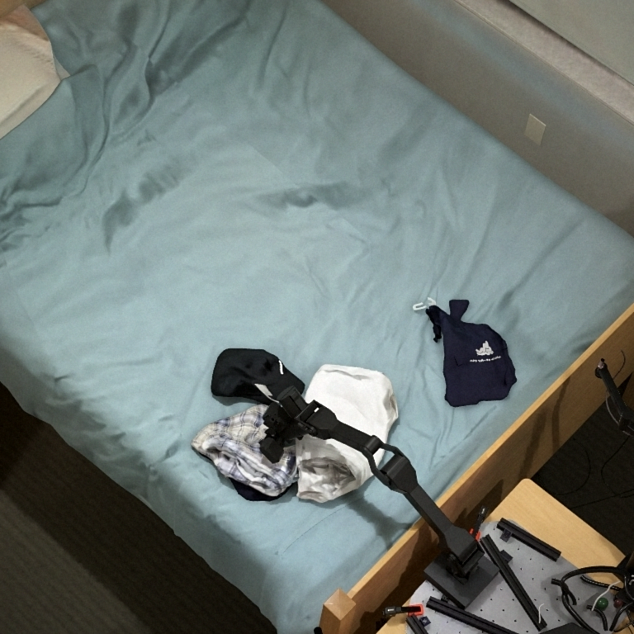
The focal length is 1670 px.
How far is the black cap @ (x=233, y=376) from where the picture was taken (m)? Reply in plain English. Roughly 4.57 m.
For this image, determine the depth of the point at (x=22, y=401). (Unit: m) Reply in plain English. Maybe 4.88 m.
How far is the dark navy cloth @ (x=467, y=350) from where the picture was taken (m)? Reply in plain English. 4.63 m or so.
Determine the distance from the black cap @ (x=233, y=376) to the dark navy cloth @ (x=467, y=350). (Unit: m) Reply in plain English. About 0.65 m.
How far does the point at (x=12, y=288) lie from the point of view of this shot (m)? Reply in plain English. 4.76 m.
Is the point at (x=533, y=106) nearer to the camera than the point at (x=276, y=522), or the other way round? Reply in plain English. The point at (x=276, y=522) is closer to the camera.
